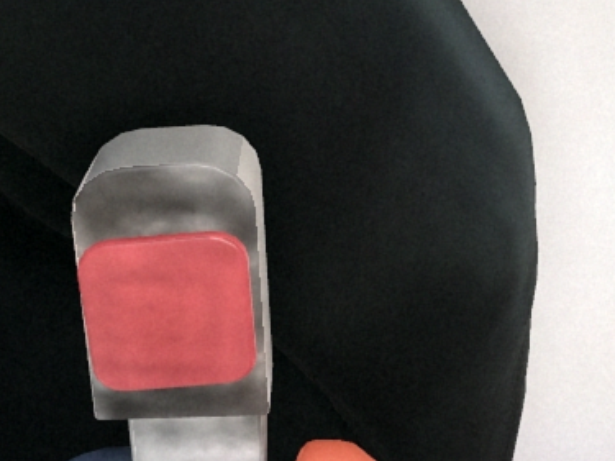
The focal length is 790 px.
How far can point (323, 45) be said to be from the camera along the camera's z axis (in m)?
0.082

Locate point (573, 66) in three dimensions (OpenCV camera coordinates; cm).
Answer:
(4.6, -2.9, 13.4)

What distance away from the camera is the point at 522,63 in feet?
0.440

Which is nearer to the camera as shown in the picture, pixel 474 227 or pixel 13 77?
pixel 13 77

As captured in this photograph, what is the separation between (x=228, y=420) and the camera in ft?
0.230

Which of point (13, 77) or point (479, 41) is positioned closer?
point (13, 77)

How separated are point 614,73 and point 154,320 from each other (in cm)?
10.4

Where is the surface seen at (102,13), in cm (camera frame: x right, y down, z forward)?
(-1.8, -1.9, 7.0)

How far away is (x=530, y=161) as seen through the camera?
0.110 metres

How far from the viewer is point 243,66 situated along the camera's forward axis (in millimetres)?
77

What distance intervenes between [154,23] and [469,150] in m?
0.042

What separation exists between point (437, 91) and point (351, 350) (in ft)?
0.105

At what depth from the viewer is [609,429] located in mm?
195

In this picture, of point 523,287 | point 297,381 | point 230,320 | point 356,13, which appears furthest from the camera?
point 297,381

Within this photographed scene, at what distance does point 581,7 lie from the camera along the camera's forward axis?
128mm

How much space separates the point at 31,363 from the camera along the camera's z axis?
0.157 meters

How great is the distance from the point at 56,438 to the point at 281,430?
46mm

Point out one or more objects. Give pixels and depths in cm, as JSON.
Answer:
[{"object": "usb stick", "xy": [150, 337], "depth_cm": 6.3}]
